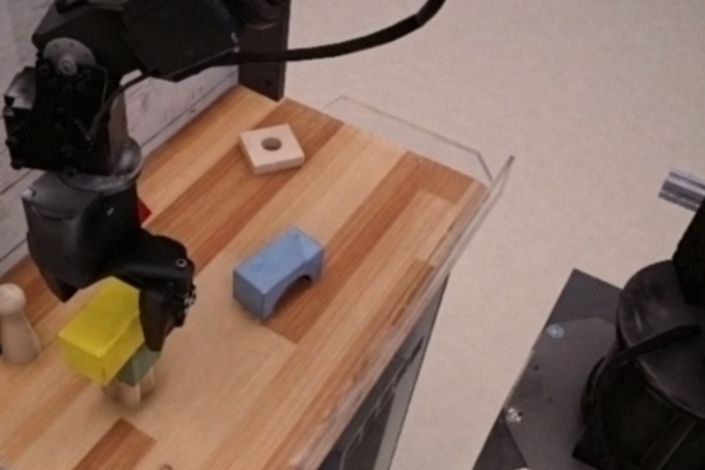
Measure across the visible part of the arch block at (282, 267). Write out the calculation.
True span: about 6.6 cm
Edges: (239, 301), (315, 242)
Apparent span = sqrt((315 - 239)^2 + (301 - 242)^2) = 96 px
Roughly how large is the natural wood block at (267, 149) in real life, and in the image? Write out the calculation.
True span: about 4.5 cm
Edges: (244, 154), (297, 143)
Apparent span = sqrt((297 - 244)^2 + (154 - 143)^2) = 54 px
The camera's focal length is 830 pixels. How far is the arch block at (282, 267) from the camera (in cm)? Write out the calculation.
Depth = focal length * true span / apparent span = 830 * 6.6 / 96 = 57.1 cm
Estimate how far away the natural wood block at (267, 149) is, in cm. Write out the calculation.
Depth = focal length * true span / apparent span = 830 * 4.5 / 54 = 69.2 cm
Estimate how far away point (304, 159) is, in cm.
67.4
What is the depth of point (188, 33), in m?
0.280
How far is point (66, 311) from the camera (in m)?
0.554
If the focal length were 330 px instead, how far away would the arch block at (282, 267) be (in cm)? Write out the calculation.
Depth = focal length * true span / apparent span = 330 * 6.6 / 96 = 22.7 cm
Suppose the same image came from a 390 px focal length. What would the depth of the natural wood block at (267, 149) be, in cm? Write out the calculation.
Depth = focal length * true span / apparent span = 390 * 4.5 / 54 = 32.5 cm
